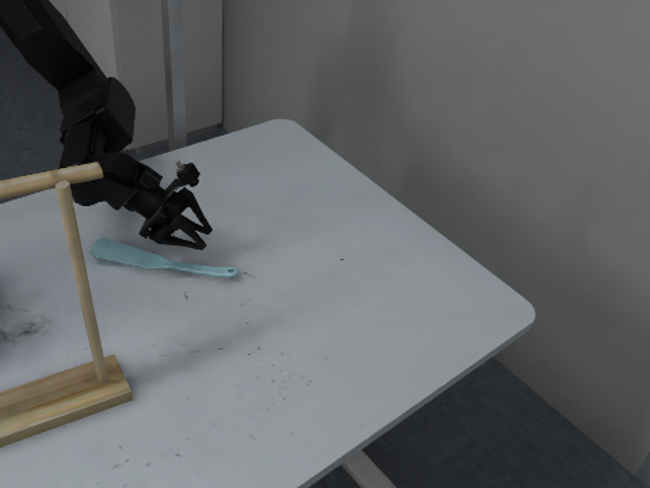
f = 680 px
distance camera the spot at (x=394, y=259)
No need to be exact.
About 1.3 m
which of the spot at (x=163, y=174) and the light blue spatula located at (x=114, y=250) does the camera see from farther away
The spot at (x=163, y=174)
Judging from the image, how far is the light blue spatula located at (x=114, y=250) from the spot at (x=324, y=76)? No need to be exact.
About 1.3 m
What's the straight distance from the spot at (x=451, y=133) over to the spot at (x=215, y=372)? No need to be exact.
About 1.2 m
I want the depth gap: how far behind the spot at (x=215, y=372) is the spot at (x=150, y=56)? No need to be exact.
About 1.5 m
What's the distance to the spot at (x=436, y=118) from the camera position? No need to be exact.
About 2.0 m
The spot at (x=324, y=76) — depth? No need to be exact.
About 2.4 m
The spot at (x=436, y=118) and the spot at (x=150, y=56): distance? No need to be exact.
About 1.2 m
